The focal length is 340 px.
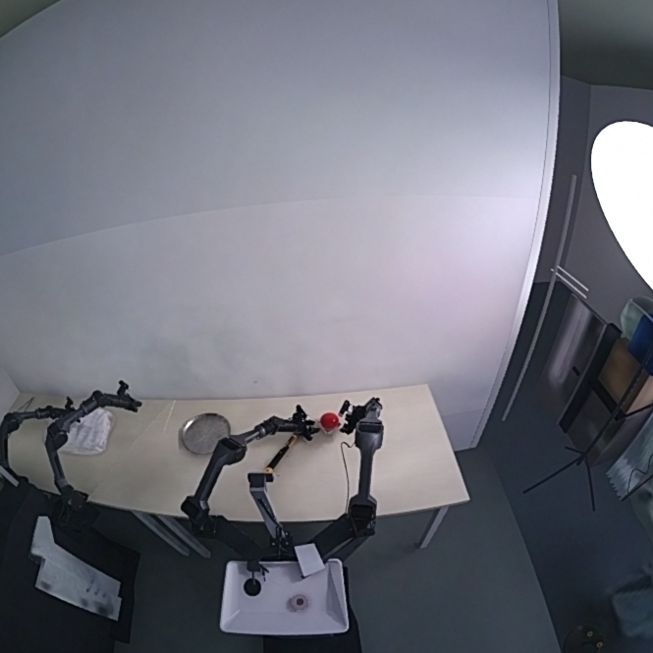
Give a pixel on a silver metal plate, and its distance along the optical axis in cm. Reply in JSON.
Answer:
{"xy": [206, 439], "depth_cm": 152.2}

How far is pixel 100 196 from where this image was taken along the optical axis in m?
1.086

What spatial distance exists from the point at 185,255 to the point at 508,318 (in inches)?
60.09

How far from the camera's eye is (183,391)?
1703 mm

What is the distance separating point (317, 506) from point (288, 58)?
1647 mm

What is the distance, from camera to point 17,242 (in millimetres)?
1137

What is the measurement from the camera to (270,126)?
1.005m

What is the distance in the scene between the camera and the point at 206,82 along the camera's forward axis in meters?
0.893

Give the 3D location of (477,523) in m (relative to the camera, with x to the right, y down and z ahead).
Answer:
(0.916, 1.236, 1.705)

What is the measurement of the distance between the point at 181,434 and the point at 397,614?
1.492 m

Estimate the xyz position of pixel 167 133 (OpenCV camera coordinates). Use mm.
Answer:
(-579, -682, 981)

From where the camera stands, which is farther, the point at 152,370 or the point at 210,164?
the point at 152,370

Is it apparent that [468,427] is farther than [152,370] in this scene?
Yes

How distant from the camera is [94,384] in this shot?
5.485 ft

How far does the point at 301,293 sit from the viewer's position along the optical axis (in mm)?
1393

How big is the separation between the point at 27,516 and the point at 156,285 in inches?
48.83

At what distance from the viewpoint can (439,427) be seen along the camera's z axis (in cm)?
150.3

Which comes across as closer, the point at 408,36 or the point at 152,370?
the point at 408,36
